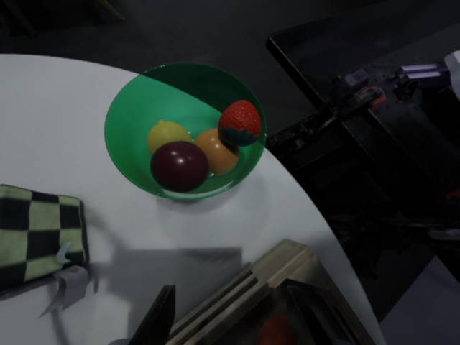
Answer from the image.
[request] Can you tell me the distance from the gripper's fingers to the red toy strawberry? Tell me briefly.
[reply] Distance is 126 mm.
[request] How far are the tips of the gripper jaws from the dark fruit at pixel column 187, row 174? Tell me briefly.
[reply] 89 mm.
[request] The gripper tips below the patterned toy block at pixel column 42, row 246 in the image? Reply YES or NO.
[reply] YES.
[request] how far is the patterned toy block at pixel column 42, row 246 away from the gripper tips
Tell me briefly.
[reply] About 168 mm.
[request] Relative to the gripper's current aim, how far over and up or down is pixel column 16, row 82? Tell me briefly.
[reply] It needs 332 mm to the left and 220 mm up.
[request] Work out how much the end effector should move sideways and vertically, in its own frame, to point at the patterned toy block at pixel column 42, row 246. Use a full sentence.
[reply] The gripper should go 165 mm to the left and 15 mm up.
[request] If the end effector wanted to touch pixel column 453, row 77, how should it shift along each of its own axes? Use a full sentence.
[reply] It's 337 mm to the right, 224 mm up and 114 mm forward in the gripper's frame.
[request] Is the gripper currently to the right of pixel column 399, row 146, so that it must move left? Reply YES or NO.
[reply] NO
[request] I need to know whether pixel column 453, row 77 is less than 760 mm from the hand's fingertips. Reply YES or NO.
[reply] YES
